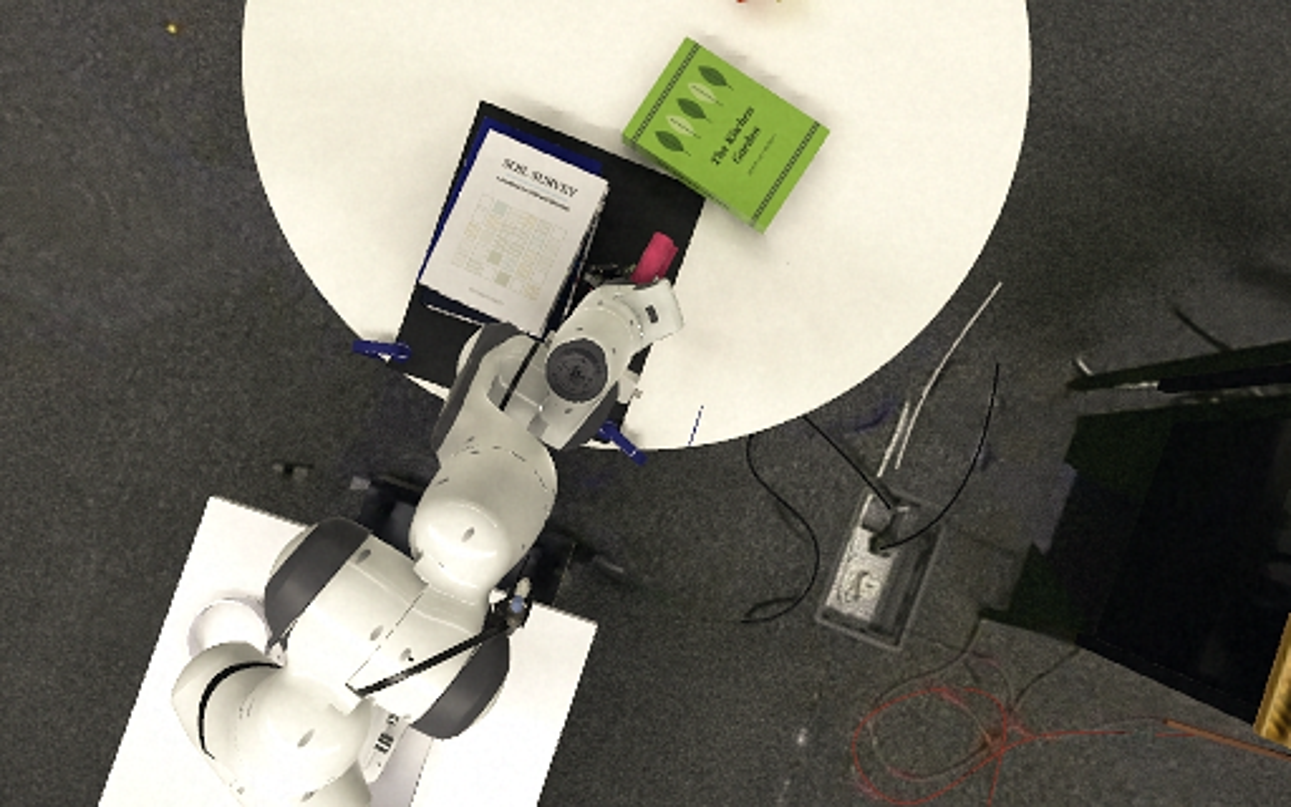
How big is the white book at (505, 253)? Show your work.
True span ≈ 23.6 cm
Opposite edges: (479, 311), (550, 156)
Span in pixels = √((550 − 479)² + (311 − 156)²) = 170 px
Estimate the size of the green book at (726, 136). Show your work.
True span ≈ 25.3 cm
Opposite edges: (652, 88), (796, 182)
Span in pixels = √((796 − 652)² + (182 − 88)²) = 172 px
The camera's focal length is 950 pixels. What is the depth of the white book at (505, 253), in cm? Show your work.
Depth = focal length × true span ÷ span in pixels = 950 × 23.6 ÷ 170 = 131.9 cm
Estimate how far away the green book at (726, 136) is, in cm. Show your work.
Depth = focal length × true span ÷ span in pixels = 950 × 25.3 ÷ 172 = 139.7 cm
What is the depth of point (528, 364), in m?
1.083
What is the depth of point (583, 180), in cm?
131.2
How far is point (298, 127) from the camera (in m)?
1.431
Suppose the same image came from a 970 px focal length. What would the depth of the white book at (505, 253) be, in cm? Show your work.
Depth = focal length × true span ÷ span in pixels = 970 × 23.6 ÷ 170 = 134.7 cm
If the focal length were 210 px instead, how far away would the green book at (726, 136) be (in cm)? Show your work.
Depth = focal length × true span ÷ span in pixels = 210 × 25.3 ÷ 172 = 30.9 cm
